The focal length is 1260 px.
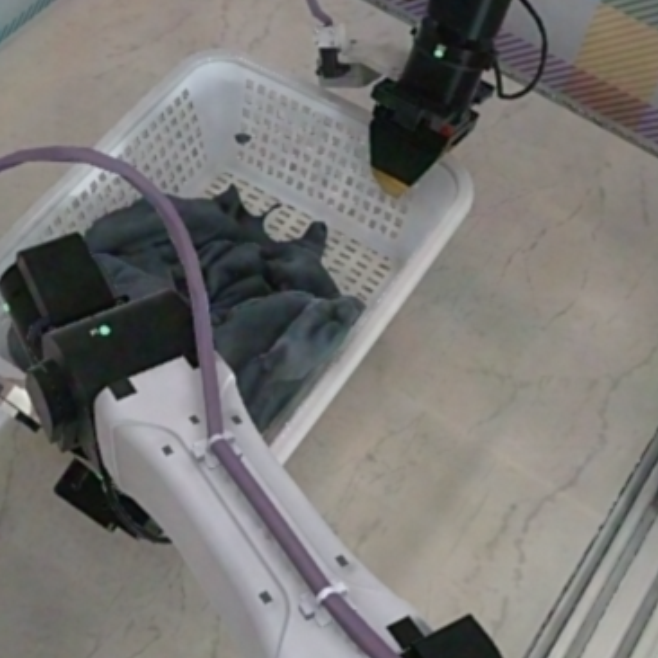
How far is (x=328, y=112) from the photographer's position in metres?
1.004

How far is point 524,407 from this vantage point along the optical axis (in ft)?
3.493

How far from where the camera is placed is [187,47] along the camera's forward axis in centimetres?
124.3

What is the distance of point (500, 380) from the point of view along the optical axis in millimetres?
1076

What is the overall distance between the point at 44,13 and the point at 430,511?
0.636 meters

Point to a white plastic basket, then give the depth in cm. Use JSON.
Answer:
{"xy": [223, 83], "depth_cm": 103.4}

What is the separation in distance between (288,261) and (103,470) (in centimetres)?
40.1

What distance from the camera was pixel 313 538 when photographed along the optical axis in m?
0.503

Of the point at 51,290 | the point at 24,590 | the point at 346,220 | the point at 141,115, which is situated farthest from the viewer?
the point at 346,220

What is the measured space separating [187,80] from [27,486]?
13.66 inches

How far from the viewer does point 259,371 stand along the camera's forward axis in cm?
87.1

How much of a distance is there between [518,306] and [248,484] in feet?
2.133

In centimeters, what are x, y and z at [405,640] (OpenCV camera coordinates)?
(2.7, 11.3, 46.7)

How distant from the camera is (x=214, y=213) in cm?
101.1

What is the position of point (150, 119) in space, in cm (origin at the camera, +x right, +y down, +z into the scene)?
(-14.2, -16.7, 98.8)

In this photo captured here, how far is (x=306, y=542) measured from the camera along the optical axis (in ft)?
1.639

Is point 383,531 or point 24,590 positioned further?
point 383,531
